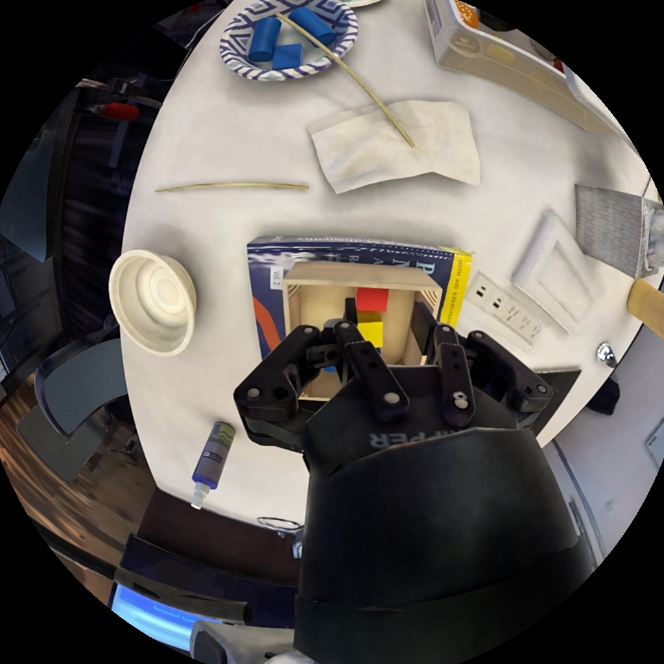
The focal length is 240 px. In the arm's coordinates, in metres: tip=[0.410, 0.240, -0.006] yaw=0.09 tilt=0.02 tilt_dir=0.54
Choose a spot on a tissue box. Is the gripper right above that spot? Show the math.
Tissue box: at (587, 228)
Spot straight below the gripper: (373, 284)
Offset right in the image: about 0.339 m
Offset up in the image: about 0.110 m
Image right, in the arm's axes = (cos(yaw), sin(yaw)) = (cos(0.09), sin(0.09)) = (0.996, 0.090)
Image up, in the arm's axes = (-sin(yaw), cos(yaw)) = (-0.090, 0.996)
Move = offset right * image right + offset up * image up = 0.339 * (0.996, 0.090) + 0.110 * (-0.090, 0.996) = (0.328, 0.140) m
Goal = tip + move = (0.410, 0.240) + (0.328, 0.140) = (0.738, 0.380) m
Distance to move = sqrt(0.328^2 + 0.140^2) = 0.357 m
Lined up (within 0.02 m)? 0.357 >= 0.02, so no
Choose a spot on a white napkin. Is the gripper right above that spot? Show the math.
White napkin: at (346, 137)
Spot straight below the gripper: (373, 284)
Offset right in the image: about -0.027 m
Offset up in the image: about 0.148 m
Image right, in the arm's axes = (cos(yaw), sin(yaw)) = (cos(0.09), sin(0.09)) = (0.996, 0.090)
Image up, in the arm's axes = (-sin(yaw), cos(yaw)) = (-0.090, 0.996)
Move = offset right * image right + offset up * image up = -0.027 * (0.996, 0.090) + 0.148 * (-0.090, 0.996) = (-0.040, 0.145) m
Goal = tip + move = (0.410, 0.240) + (-0.040, 0.145) = (0.370, 0.385) m
Distance to move = sqrt((-0.040)^2 + 0.145^2) = 0.150 m
Lined up (within 0.02 m)? 0.150 >= 0.02, so no
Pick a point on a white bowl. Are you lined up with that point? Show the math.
White bowl: at (165, 325)
Spot straight below the gripper: (373, 284)
Offset right in the image: about -0.298 m
Offset up in the image: about -0.083 m
Image right, in the arm's axes = (cos(yaw), sin(yaw)) = (cos(0.09), sin(0.09)) = (0.996, 0.090)
Image up, in the arm's axes = (-sin(yaw), cos(yaw)) = (-0.090, 0.996)
Move = offset right * image right + offset up * image up = -0.298 * (0.996, 0.090) + (-0.083) * (-0.090, 0.996) = (-0.289, -0.109) m
Goal = tip + move = (0.410, 0.240) + (-0.289, -0.109) = (0.121, 0.131) m
Distance to move = sqrt((-0.289)^2 + (-0.109)^2) = 0.309 m
Lined up (within 0.02 m)? 0.309 >= 0.02, so no
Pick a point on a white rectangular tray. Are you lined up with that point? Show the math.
White rectangular tray: at (556, 277)
Spot straight below the gripper: (373, 284)
Offset right in the image: about 0.304 m
Offset up in the image: about 0.018 m
Image right, in the arm's axes = (cos(yaw), sin(yaw)) = (cos(0.09), sin(0.09)) = (0.996, 0.090)
Image up, in the arm's axes = (-sin(yaw), cos(yaw)) = (-0.090, 0.996)
Move = offset right * image right + offset up * image up = 0.304 * (0.996, 0.090) + 0.018 * (-0.090, 0.996) = (0.301, 0.045) m
Goal = tip + move = (0.410, 0.240) + (0.301, 0.045) = (0.711, 0.285) m
Distance to move = sqrt(0.301^2 + 0.045^2) = 0.304 m
Lined up (within 0.02 m)? 0.304 >= 0.02, so no
